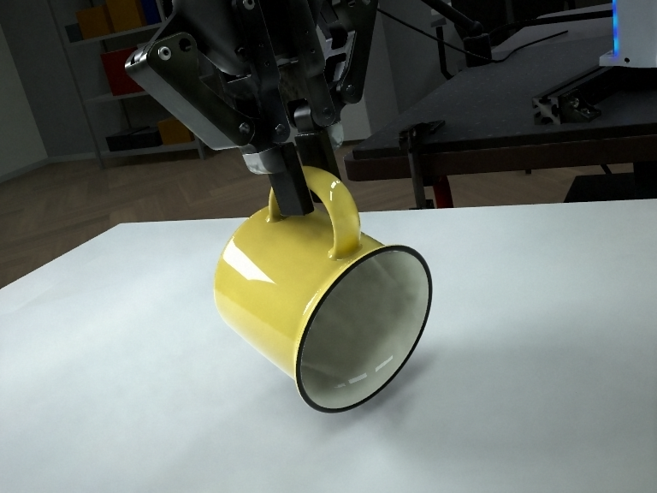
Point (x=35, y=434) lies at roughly 460 millimetres from the camera.
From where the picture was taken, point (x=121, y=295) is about 665 millimetres away.
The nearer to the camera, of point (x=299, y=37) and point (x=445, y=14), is point (x=299, y=37).
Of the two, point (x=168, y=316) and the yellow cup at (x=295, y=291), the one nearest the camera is the yellow cup at (x=295, y=291).
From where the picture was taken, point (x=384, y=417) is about 392 millimetres away.
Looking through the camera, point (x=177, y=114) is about 322 millimetres away.
